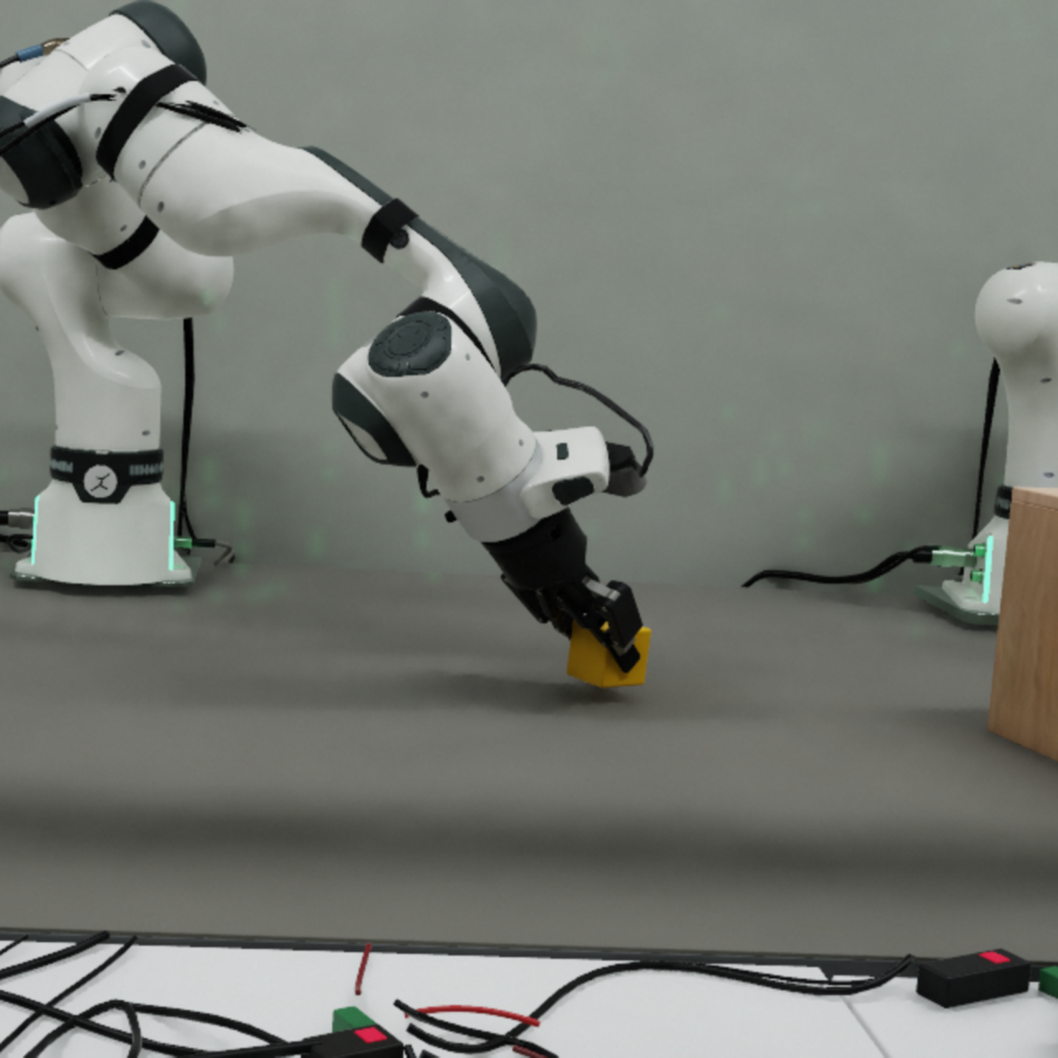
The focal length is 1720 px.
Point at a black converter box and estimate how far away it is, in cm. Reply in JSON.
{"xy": [981, 974], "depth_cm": 87.9}
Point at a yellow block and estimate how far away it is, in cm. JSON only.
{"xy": [581, 667], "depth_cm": 148.0}
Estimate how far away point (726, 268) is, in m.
2.084
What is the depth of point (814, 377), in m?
2.109
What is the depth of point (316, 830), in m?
1.081
